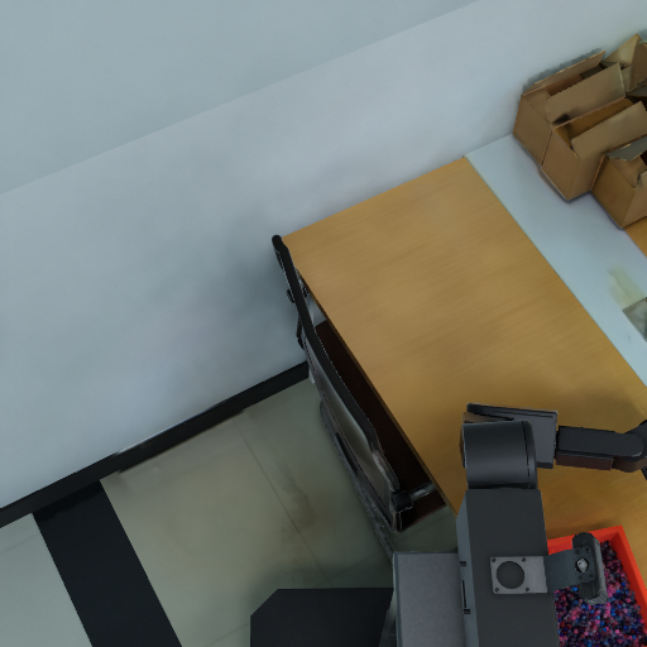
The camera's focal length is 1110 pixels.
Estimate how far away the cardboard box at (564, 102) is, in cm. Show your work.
Physical size ~ 26.9 cm
Endpoints: (518, 140), (610, 65)
Apparent size = sqrt((610 - 518)**2 + (140 - 65)**2) = 119 px
Depth = focal length * physical size / apparent size = 1110 * 26.9 / 119 = 250.9 cm
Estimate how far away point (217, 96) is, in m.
2.032
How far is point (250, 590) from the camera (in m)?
2.845
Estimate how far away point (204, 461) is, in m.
3.022
